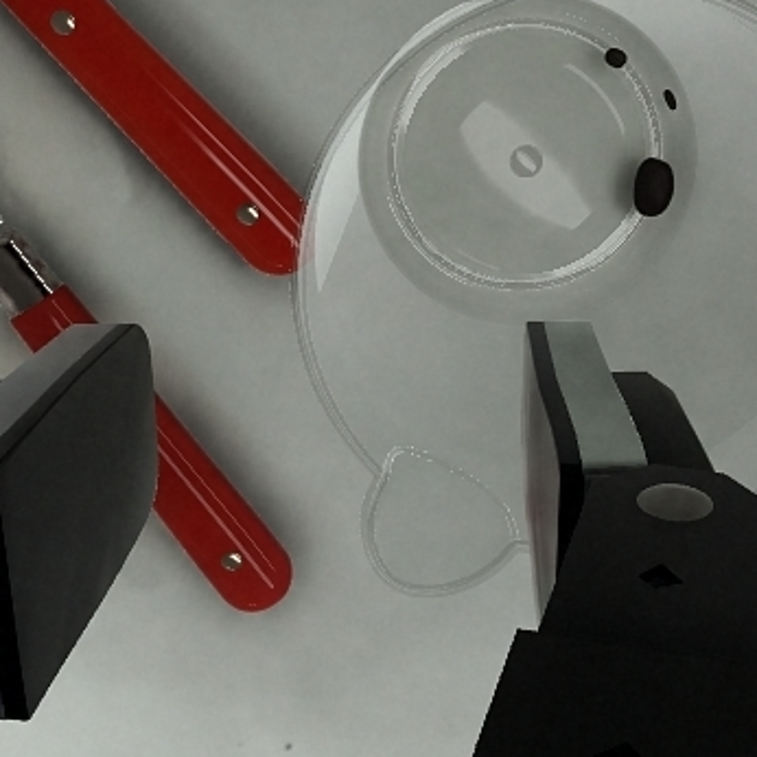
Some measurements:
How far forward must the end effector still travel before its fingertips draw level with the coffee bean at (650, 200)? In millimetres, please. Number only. 108
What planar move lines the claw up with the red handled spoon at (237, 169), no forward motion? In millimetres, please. left: 31, up: 4
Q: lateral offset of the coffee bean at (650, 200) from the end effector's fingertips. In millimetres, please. right: 53
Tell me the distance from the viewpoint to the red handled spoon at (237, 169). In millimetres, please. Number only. 211
